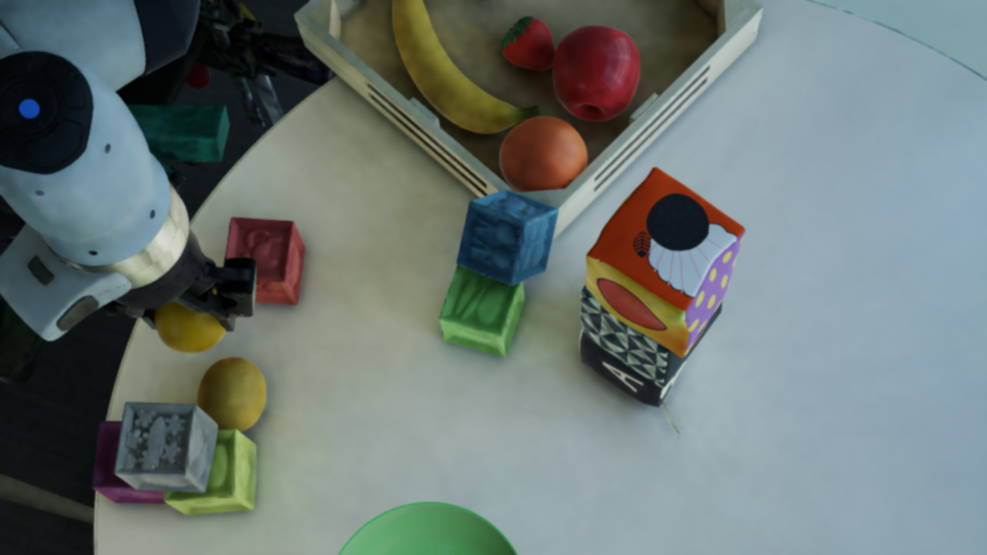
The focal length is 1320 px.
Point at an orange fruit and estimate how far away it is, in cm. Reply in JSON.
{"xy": [538, 146], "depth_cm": 107.4}
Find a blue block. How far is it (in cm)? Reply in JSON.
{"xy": [495, 244], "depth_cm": 103.7}
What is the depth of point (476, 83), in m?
1.179
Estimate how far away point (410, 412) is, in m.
1.077
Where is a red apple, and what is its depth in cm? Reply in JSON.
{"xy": [580, 77], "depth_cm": 109.8}
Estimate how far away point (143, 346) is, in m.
1.110
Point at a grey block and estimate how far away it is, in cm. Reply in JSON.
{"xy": [159, 433], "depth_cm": 96.8}
